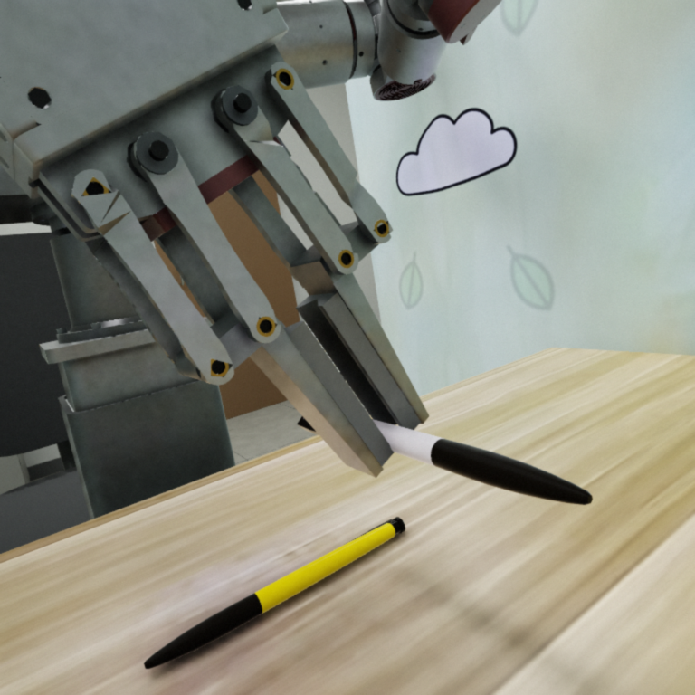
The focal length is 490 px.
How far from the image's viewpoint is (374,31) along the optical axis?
64.7cm

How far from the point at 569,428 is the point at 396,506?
167 millimetres

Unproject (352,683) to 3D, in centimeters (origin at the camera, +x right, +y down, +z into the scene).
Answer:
(0.2, 12.6, 18.6)

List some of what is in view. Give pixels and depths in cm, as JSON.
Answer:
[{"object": "yellow pen", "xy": [232, 616], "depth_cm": 22.2}, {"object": "white pen", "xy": [523, 480], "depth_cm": 13.4}]

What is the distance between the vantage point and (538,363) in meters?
0.60

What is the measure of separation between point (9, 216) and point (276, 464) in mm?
424

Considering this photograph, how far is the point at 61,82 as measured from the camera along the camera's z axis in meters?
0.11

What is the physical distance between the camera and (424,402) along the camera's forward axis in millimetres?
520

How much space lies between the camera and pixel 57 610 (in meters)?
0.26

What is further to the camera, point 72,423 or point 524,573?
point 72,423

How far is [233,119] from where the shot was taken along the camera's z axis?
0.449 ft

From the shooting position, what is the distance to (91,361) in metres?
0.51

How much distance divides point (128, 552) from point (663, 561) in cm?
29.6

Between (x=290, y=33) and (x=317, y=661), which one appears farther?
(x=290, y=33)

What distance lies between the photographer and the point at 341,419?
0.17m

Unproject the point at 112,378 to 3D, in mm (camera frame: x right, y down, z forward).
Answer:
(-248, 33, 522)

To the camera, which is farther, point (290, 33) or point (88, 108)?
point (290, 33)

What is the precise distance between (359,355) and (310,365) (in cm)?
2.0
